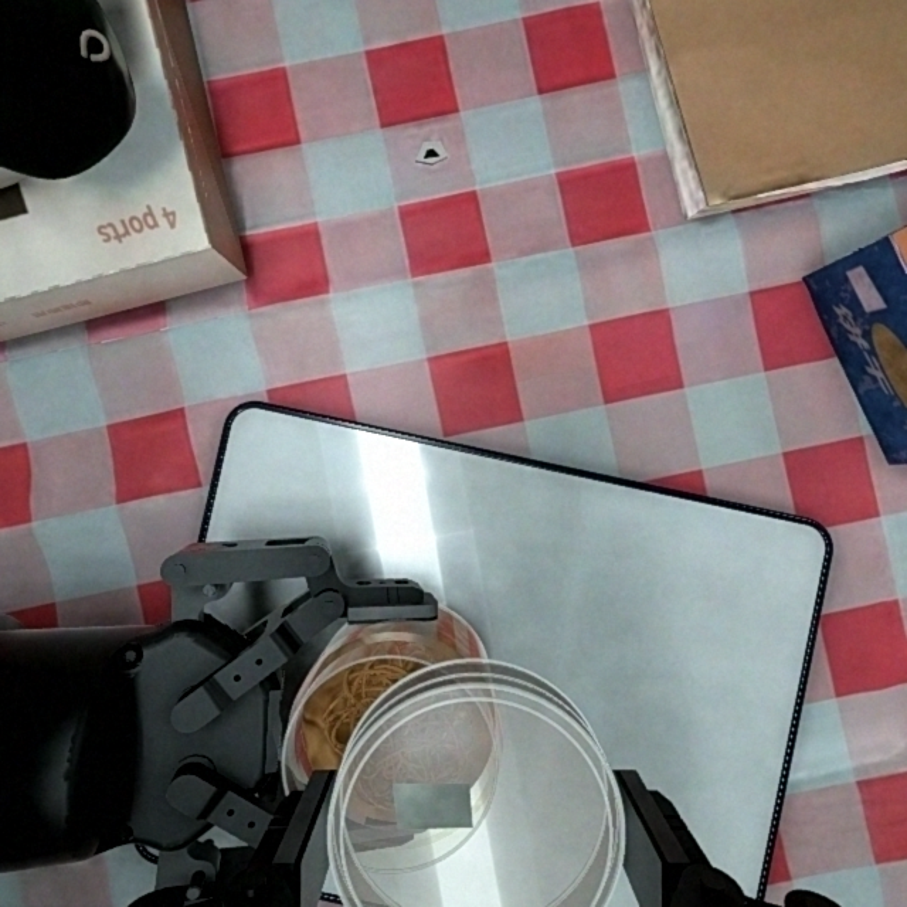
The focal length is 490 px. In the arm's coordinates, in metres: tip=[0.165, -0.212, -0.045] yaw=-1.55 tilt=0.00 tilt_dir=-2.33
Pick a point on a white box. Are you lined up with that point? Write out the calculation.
White box: pixel (203, 121)
Spot straight below the gripper: (469, 727)
Offset right in the image ≈ -0.129 m
Offset up in the image ≈ 0.268 m
Image right, in the arm's axes = (cos(yaw), sin(yaw)) = (cos(-1.55), sin(-1.55)) = (0.021, -1.000)
Image up, in the arm's axes = (-sin(yaw), cos(yaw)) = (1.000, 0.021)
Move = offset right × image right + offset up × image up = -0.129 × (0.021, -1.000) + 0.268 × (1.000, 0.021) = (0.265, 0.135) m
Target = tip + move = (0.165, -0.212) + (0.265, 0.135) = (0.430, -0.077) m
Length of the move = √(0.265² + 0.135²) = 0.297 m
Lined up (within 0.02 m)? 0.297 ≥ 0.02, so no
